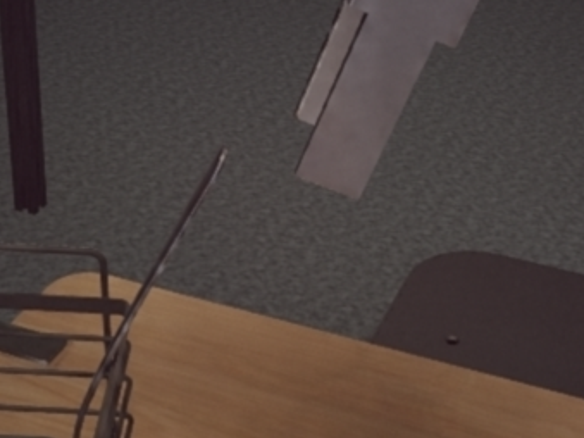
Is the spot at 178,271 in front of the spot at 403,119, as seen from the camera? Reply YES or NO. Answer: YES
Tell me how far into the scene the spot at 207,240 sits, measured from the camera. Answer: 1.83 meters
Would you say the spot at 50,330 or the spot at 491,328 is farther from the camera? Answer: the spot at 491,328
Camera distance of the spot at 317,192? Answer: 1.98 meters
